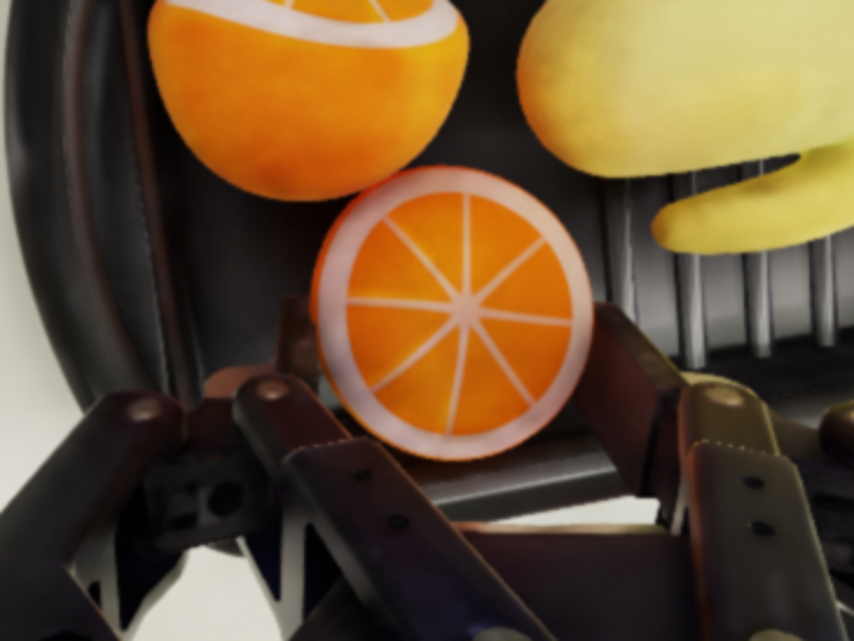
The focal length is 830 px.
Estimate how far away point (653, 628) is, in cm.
8.4
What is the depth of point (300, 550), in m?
0.10
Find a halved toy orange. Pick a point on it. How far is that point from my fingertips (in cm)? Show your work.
Where the fingertips would meet: pixel (440, 333), depth ≈ 17.4 cm
Halved toy orange: pixel (424, 331), depth ≈ 14.6 cm
Ahead = object depth − fingertip depth = 14.6 − 17.4 = -2.8 cm
Right of the fingertips ≈ -0.7 cm
Down from the fingertips ≈ -0.3 cm
Straight-line distance = √(ahead² + right² + down²) = √((-2.8)² + (-0.7)² + (-0.3)²) = 2.9 cm
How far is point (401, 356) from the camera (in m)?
0.15
